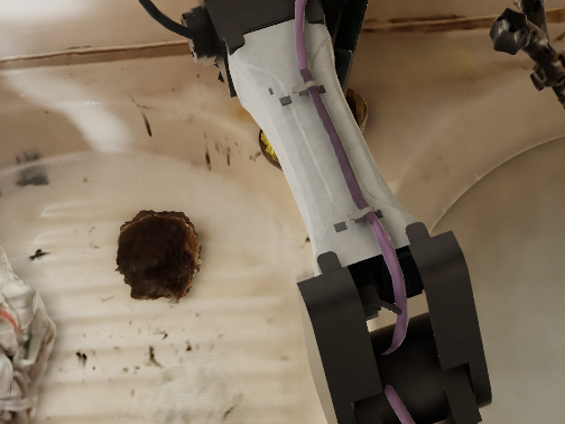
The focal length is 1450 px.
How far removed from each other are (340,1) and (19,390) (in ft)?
1.308

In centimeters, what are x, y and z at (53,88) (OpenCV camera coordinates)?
(-20.2, -10.9, 127.6)

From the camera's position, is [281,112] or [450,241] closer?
[450,241]

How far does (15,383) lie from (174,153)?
27.3 centimetres

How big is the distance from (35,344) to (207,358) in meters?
0.141

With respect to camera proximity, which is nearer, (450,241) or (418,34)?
(450,241)

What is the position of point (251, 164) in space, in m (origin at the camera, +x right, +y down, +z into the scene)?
(-0.027, -0.041, 1.261)

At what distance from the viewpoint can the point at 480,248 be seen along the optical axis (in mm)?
1242

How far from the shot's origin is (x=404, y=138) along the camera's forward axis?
1.226 meters

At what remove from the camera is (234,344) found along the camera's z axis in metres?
1.193

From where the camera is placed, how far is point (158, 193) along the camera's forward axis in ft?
4.255

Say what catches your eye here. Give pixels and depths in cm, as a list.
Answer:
- dark tap handle (511, 28): 100.1 cm

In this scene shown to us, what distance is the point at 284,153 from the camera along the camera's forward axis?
846 mm

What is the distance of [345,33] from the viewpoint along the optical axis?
1086 millimetres

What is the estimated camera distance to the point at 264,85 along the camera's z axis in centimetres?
86.4

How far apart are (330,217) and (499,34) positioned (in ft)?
0.865

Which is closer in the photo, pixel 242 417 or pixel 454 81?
pixel 242 417

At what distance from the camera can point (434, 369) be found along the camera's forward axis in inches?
32.14
